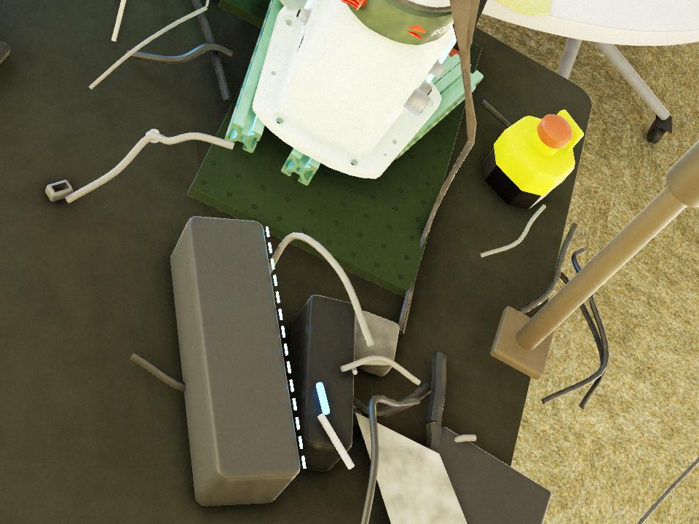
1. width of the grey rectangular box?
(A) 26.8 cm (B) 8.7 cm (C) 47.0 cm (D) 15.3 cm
B
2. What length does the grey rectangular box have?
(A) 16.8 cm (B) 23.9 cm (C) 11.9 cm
B
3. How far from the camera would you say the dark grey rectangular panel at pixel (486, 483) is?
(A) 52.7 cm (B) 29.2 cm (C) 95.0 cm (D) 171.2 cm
C
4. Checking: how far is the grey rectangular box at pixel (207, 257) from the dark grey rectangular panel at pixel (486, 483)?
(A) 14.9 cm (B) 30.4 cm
B
